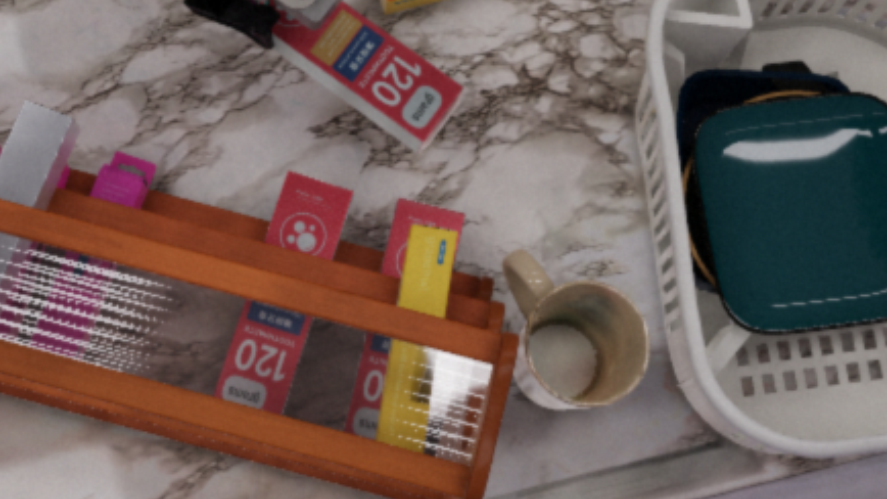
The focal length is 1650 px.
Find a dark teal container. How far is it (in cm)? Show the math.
Pixel: (838, 250)
Edge pixels: (792, 96), (834, 328)
Span in pixels = sqrt((834 - 792)**2 + (328 - 96)**2) = 236 px
Actual span ~ 18.8 cm
Depth = focal length * actual span / span in pixels = 1650 * 18.8 / 236 = 131.4 cm
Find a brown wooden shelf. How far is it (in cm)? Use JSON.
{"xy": [229, 342], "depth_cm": 105.8}
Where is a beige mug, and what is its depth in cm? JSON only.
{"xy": [561, 340], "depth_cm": 135.0}
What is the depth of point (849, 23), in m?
1.43
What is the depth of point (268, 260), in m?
1.21
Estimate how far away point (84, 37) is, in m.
1.41
